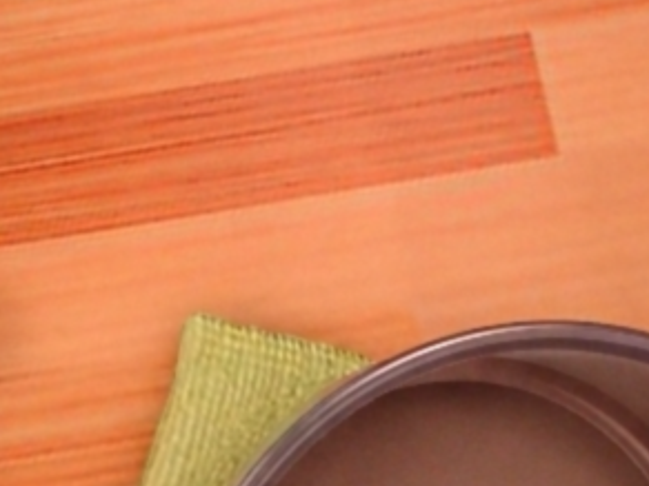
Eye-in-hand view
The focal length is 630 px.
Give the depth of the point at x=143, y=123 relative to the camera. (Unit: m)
~0.142 metres

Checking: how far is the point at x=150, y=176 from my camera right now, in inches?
~5.5 inches

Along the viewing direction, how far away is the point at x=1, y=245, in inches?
~5.2 inches

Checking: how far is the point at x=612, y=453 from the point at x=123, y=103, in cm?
~11.9 centimetres

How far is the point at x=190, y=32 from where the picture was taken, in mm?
~148 millimetres

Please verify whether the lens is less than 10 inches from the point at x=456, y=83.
Yes

